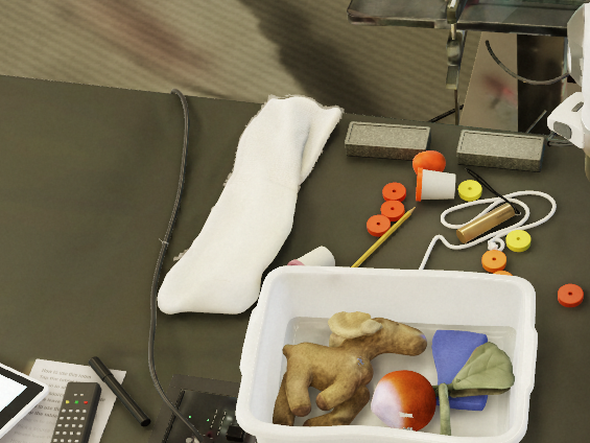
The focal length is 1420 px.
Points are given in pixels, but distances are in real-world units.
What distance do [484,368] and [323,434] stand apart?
0.24m

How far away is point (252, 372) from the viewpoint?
180.3cm

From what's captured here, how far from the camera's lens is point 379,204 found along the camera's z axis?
210.2cm

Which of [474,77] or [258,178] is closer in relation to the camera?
[258,178]

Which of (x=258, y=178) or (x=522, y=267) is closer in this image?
(x=522, y=267)

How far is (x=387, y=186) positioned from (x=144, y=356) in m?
0.44

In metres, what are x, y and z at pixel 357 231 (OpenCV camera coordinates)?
(0.092, 0.014, 2.072)

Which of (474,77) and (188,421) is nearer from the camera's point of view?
(188,421)

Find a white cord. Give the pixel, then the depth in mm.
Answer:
(498, 234), 2028 mm

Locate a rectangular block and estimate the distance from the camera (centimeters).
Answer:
(518,150), 210.2 centimeters

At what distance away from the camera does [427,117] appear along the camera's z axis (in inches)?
127.77

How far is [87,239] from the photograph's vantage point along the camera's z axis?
6.977ft

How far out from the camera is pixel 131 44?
139.50 inches

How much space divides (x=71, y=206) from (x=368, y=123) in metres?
0.47

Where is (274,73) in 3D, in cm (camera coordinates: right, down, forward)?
(-5.0, -35.5, 340.7)

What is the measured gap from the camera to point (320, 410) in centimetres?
187.0

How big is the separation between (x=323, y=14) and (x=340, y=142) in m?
1.39

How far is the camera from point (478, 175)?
211.6cm

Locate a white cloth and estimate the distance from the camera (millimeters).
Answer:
(221, 274), 1991 millimeters

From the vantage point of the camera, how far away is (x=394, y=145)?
213.7 cm
